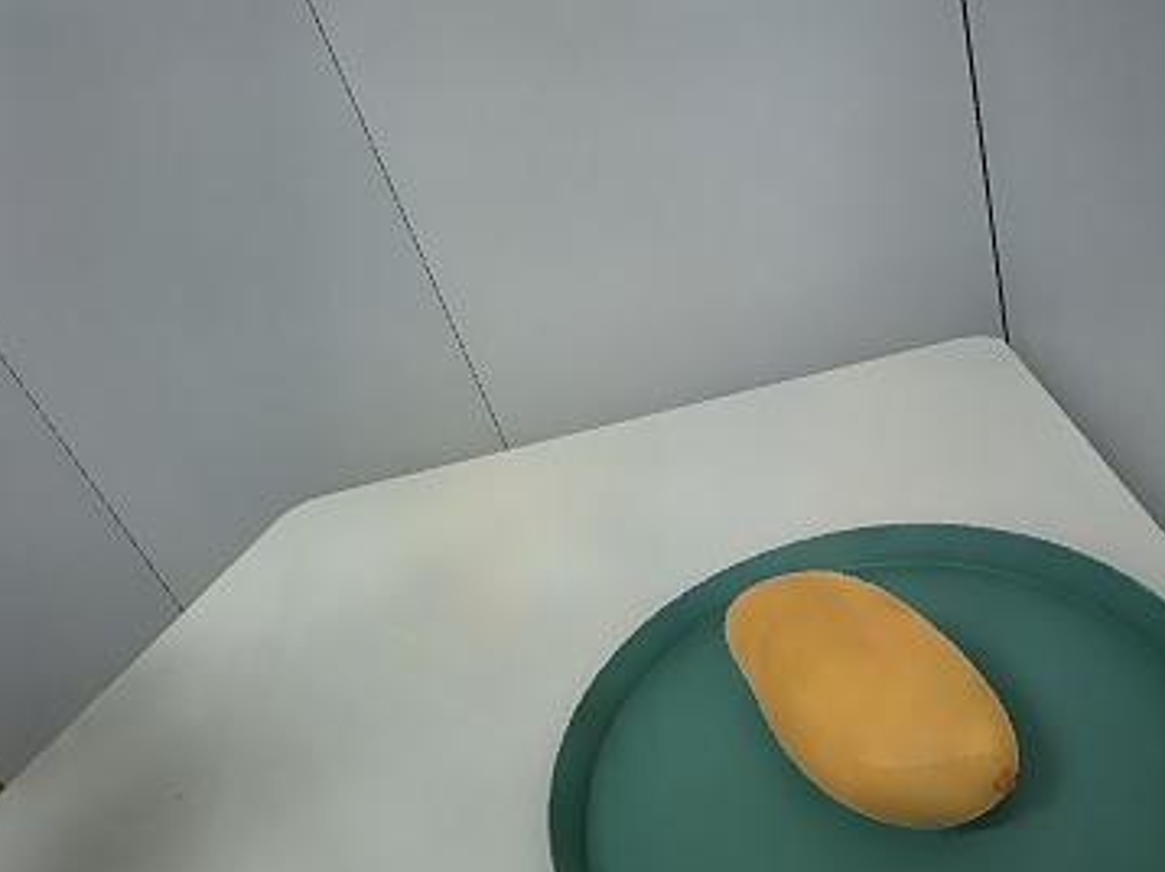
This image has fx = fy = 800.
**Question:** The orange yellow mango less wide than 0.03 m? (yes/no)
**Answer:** No.

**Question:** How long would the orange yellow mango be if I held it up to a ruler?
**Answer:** 0.105 m.

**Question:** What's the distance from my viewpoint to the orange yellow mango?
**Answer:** 0.235 m.

